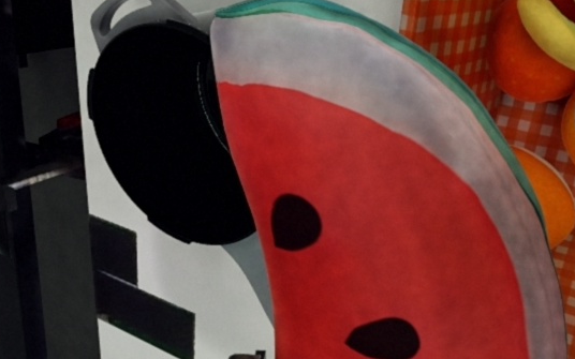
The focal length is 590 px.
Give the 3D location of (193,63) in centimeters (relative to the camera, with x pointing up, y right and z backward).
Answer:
(7.0, -5.6, -36.4)

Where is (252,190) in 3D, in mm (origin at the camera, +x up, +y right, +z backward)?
(-2, -5, -91)

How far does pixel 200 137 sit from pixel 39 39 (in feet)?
0.92

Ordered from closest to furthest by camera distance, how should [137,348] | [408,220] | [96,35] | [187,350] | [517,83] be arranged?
[408,220]
[517,83]
[96,35]
[187,350]
[137,348]

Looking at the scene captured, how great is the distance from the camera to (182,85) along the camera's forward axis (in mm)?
366

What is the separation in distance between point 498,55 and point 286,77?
185 millimetres

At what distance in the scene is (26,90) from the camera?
1.74m

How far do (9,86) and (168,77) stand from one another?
0.16 m

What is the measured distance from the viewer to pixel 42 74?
1680 millimetres

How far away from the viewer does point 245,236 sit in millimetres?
295

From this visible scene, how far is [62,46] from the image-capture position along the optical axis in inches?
23.30

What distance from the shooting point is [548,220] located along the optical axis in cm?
23.8

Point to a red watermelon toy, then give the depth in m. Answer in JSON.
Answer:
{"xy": [349, 122], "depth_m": 0.080}

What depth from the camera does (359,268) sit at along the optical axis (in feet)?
0.29

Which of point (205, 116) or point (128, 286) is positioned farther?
point (128, 286)

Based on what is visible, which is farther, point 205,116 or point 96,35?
point 205,116

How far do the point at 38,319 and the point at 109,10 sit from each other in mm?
346

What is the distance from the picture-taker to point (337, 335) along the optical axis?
3.70 inches
